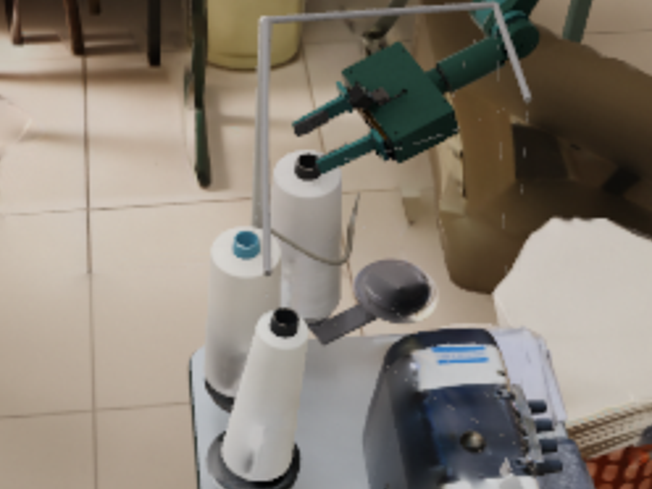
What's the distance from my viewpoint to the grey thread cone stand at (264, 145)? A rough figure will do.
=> Approx. 1.3 meters
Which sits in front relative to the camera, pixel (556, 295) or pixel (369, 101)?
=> Pixel (369, 101)
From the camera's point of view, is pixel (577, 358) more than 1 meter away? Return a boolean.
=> True
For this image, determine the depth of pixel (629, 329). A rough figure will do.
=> Approx. 2.2 meters
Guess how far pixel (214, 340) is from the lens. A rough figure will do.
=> Approx. 1.6 meters
